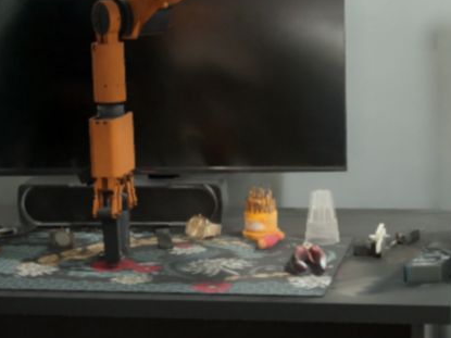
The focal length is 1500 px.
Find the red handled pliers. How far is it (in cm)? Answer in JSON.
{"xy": [321, 255], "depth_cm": 205.9}
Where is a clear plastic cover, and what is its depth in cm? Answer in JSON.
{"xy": [321, 211], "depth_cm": 222.1}
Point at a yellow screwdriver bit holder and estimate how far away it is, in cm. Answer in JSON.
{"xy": [261, 210], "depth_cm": 225.8}
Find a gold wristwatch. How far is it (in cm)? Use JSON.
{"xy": [205, 229], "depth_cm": 226.2}
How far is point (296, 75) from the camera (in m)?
2.35
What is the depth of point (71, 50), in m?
2.36
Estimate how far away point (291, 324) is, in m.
2.51
